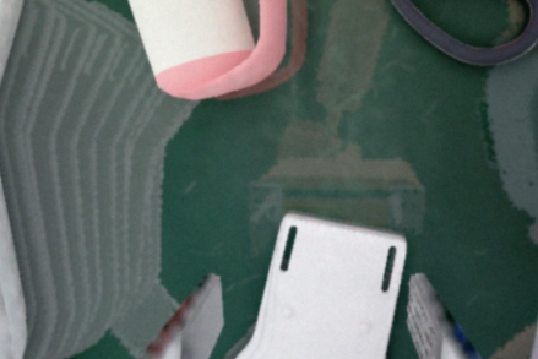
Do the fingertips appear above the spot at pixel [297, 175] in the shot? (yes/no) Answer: No.
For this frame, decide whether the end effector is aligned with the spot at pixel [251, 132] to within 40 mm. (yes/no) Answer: No.
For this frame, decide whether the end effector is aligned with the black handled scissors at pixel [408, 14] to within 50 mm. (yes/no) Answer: No.
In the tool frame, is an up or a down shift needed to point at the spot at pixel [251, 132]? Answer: Up.
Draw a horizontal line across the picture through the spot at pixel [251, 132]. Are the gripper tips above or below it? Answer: Below.
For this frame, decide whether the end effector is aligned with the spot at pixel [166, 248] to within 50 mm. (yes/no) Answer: No.
